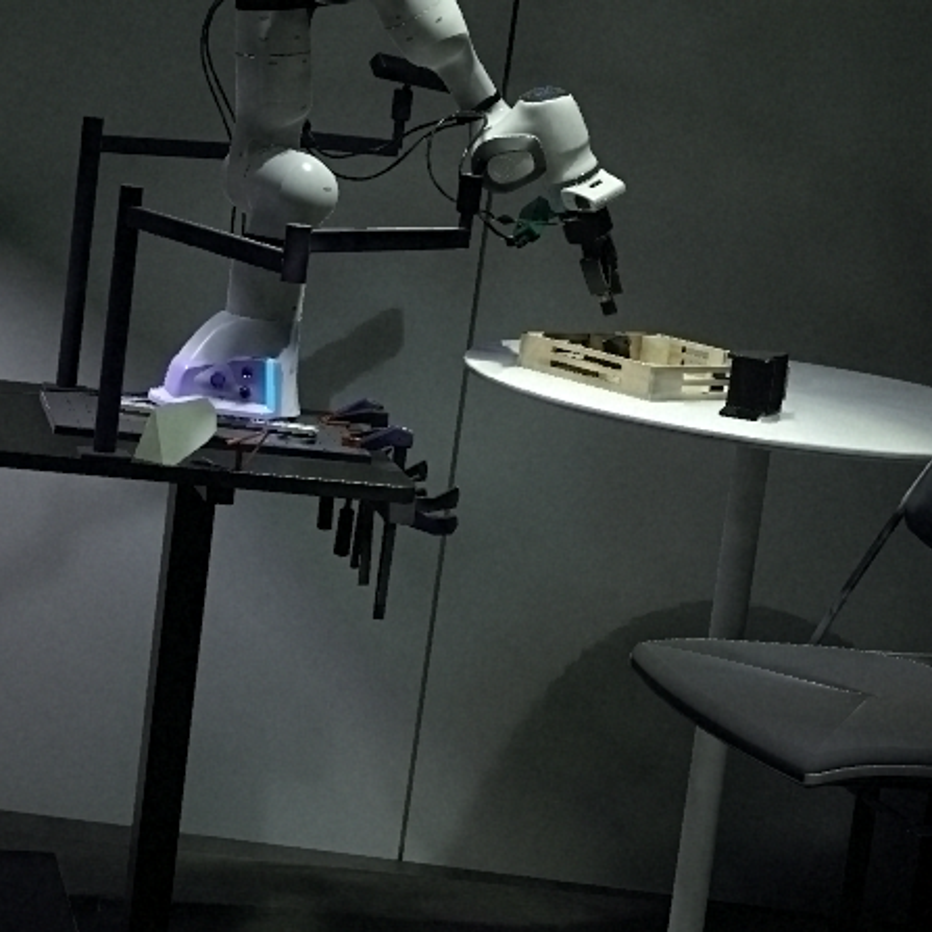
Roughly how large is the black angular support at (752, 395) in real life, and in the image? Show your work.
Actual span ≈ 10.3 cm
Edge pixels: (749, 420), (759, 350)
Apparent span = √((759 − 749)² + (420 − 350)²) = 71 px
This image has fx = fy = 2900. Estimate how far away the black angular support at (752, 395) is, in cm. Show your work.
Depth = focal length × actual span / apparent span = 2900 × 10.3 / 71 = 420.7 cm
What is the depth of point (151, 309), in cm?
514.4
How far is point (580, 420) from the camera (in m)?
5.216
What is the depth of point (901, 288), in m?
5.196
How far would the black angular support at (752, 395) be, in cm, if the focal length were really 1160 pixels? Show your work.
Depth = focal length × actual span / apparent span = 1160 × 10.3 / 71 = 168.3 cm
